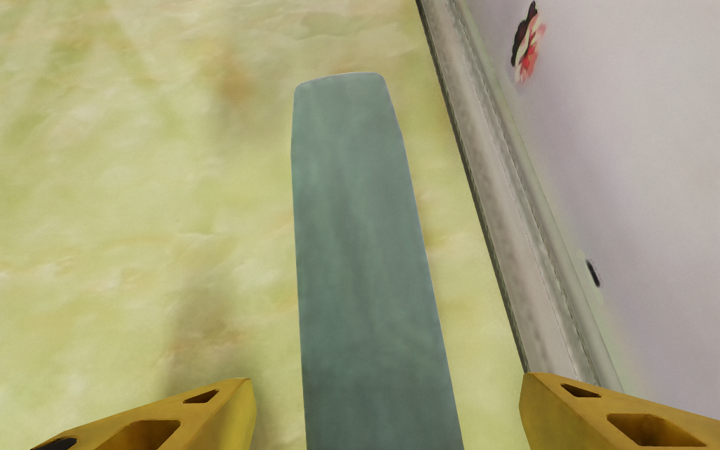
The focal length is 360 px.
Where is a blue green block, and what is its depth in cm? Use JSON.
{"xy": [361, 159], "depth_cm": 9.1}
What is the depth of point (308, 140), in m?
0.095
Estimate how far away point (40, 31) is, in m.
0.242
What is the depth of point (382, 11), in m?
0.234
